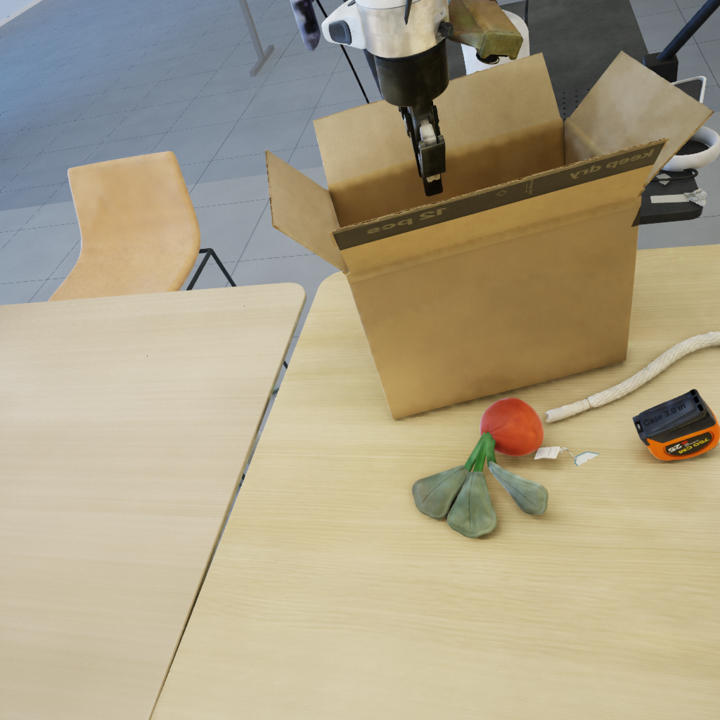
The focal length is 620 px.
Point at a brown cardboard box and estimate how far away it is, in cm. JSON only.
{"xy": [503, 274], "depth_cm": 72.4}
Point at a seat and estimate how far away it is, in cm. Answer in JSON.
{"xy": [126, 222], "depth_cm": 196.7}
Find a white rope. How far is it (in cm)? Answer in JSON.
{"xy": [661, 363], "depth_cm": 81.7}
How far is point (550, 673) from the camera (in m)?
0.606
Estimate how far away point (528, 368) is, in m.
0.835
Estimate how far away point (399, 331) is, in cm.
76.5
